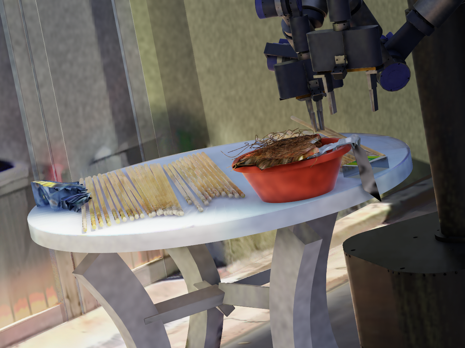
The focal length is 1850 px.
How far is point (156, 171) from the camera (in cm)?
451.0
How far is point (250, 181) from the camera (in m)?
3.97
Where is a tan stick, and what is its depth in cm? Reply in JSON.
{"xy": [177, 161], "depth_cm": 460.5}
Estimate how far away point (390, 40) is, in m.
4.13
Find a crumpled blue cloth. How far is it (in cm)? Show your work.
Position in the image: (51, 195)
Endpoints: (57, 210), (58, 181)
Size in the image = √((58 − 57)² + (210 − 181)²) = 29 px
True size ≈ 6.6 cm
Depth = focal length × true size ÷ size in the image = 1850 × 6.6 ÷ 29 = 421.0 cm
